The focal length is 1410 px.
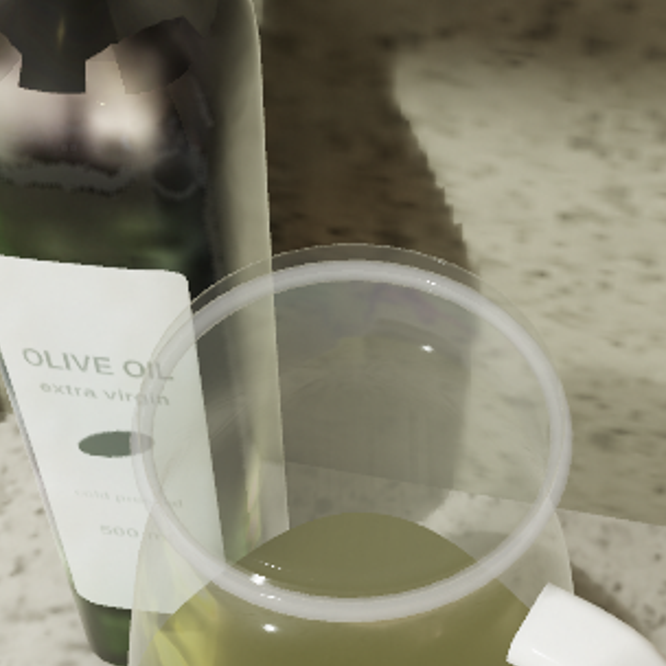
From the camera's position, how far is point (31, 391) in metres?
0.292

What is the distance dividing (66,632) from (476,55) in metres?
0.205

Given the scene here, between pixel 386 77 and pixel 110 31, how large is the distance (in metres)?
0.096

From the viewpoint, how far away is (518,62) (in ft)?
1.003

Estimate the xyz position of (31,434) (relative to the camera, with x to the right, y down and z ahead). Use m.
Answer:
(-0.065, 0.022, 0.307)

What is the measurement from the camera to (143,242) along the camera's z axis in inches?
9.92

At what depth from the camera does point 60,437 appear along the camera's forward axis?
0.303 m

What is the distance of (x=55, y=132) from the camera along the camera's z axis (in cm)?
23.8

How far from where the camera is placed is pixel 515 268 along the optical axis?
0.353 metres

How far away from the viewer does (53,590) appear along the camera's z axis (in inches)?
16.22

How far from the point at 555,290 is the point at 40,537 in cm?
17.5

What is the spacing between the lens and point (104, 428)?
0.298 metres

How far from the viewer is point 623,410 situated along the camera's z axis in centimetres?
38.5

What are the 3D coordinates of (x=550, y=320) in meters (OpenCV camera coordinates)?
(0.057, -0.003, 0.364)

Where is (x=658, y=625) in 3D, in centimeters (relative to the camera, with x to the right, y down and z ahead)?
(9.4, 8.5, 40.1)
